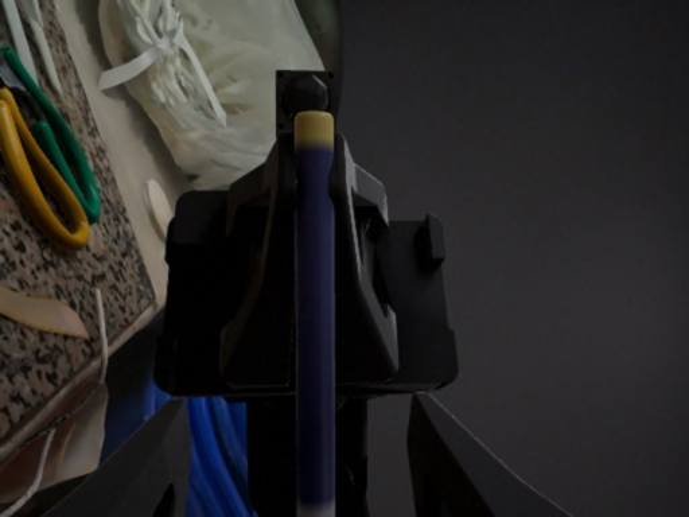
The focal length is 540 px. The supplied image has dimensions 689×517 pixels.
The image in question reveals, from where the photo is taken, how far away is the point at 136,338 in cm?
89.4

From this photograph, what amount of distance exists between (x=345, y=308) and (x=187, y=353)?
0.078 meters

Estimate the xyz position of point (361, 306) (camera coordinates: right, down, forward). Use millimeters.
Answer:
(4, 12, 136)

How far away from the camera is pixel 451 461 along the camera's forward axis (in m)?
0.080

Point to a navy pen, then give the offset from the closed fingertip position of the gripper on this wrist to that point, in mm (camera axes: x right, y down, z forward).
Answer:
[316,260], offset (3, -31, 1)

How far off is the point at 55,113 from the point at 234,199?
0.897 ft

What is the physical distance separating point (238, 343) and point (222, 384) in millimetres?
47

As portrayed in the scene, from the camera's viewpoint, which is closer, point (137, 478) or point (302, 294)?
point (137, 478)

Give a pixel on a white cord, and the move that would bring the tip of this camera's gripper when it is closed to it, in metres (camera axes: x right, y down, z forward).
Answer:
[96,384], offset (-0.152, 0.049, 0.244)

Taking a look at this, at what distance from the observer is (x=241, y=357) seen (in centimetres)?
14.9

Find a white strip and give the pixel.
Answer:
[120,72]

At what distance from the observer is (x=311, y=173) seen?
107mm

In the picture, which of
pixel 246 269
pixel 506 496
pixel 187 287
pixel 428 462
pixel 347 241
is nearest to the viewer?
pixel 506 496

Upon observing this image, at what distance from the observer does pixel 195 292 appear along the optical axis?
0.197 meters

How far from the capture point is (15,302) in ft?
0.919

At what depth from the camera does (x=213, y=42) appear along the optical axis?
2.833 ft

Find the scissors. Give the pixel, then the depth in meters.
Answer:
[14,139], 0.311 meters

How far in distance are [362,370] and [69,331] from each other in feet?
0.790

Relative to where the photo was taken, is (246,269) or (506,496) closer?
(506,496)

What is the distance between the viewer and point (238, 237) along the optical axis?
0.172 m

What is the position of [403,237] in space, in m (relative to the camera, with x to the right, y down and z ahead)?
(0.023, -0.008, 0.211)
